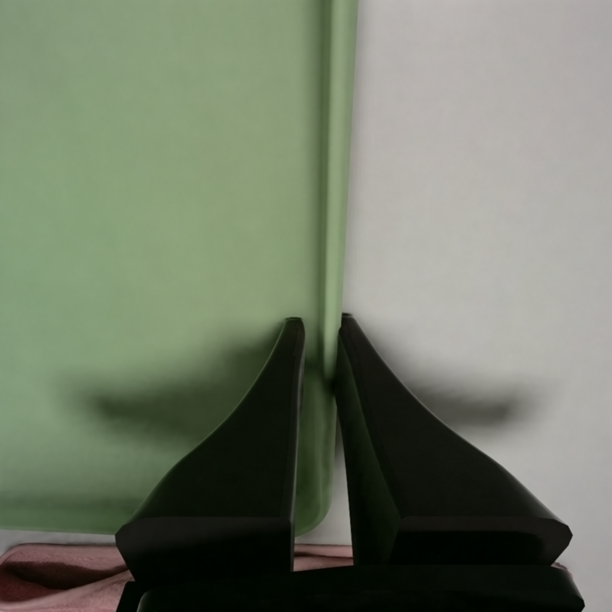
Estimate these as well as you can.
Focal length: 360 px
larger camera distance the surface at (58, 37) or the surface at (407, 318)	surface at (407, 318)
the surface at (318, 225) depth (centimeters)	9.4
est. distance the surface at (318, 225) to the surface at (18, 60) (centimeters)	7.5
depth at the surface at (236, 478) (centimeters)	5.3
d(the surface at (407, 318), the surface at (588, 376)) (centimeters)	6.8
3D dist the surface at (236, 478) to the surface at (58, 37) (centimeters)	9.6
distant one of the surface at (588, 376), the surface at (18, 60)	surface at (588, 376)
